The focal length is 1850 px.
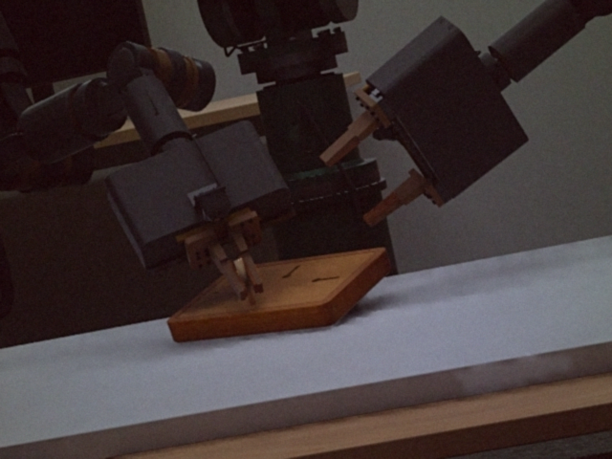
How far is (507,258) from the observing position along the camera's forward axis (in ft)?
5.59

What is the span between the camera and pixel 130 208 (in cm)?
159.8

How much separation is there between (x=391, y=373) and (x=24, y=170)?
2.633 ft

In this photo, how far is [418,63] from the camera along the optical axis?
1.58 meters

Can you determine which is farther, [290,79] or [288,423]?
[290,79]

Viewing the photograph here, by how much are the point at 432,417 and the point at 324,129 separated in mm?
868

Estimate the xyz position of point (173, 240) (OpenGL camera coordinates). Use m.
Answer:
(-0.114, -0.009, -1.586)

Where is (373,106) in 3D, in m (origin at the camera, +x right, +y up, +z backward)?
(0.058, 0.105, -1.577)

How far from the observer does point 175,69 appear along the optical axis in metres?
1.73

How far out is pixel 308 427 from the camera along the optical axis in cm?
125.5

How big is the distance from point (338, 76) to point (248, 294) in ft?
1.77

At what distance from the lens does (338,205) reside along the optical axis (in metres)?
2.03

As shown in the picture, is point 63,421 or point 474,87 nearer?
point 63,421

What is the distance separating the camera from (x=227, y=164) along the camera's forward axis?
161.9 cm

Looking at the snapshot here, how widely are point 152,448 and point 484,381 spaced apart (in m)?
0.24

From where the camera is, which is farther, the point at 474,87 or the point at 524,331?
the point at 474,87

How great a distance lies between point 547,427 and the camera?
1.15 metres

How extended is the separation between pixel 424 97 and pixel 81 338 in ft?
1.42

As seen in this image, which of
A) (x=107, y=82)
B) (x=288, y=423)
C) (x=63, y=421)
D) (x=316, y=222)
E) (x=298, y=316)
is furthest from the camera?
(x=316, y=222)

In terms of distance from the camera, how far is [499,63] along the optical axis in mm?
1628

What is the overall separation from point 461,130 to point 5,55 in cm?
63.9

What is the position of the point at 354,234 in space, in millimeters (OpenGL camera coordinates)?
(53, -6, -2037)

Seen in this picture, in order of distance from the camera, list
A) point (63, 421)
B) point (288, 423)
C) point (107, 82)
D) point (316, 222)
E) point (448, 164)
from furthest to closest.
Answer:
1. point (316, 222)
2. point (107, 82)
3. point (448, 164)
4. point (63, 421)
5. point (288, 423)
